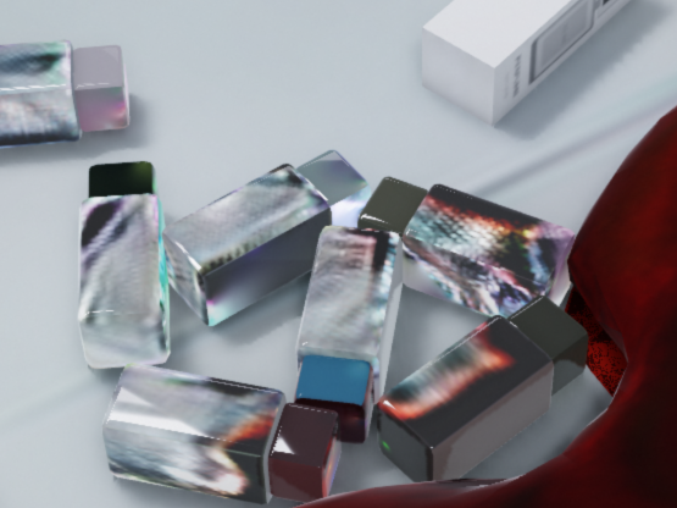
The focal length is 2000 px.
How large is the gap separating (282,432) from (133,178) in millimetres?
161

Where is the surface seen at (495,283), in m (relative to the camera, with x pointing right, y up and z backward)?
(0.070, -0.013, -0.894)

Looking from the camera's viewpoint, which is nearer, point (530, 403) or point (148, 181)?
point (530, 403)

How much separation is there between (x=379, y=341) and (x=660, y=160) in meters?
0.156

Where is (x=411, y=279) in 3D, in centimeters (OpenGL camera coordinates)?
(3.4, -1.2, -92.1)

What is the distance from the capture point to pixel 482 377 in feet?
2.780

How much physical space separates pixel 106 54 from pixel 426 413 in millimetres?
268

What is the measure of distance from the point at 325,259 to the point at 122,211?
0.319 feet

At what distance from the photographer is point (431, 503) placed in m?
0.797

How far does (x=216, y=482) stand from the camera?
84.7 centimetres

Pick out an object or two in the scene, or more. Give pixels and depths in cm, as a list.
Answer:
- bottle (458, 429): 83.2 cm

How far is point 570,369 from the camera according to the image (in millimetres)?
875

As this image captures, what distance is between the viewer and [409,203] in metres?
0.917

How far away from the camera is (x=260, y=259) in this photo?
904mm

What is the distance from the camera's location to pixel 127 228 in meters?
0.906

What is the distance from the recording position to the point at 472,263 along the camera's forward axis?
893mm

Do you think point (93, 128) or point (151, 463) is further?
point (93, 128)

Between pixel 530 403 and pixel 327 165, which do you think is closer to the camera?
pixel 530 403
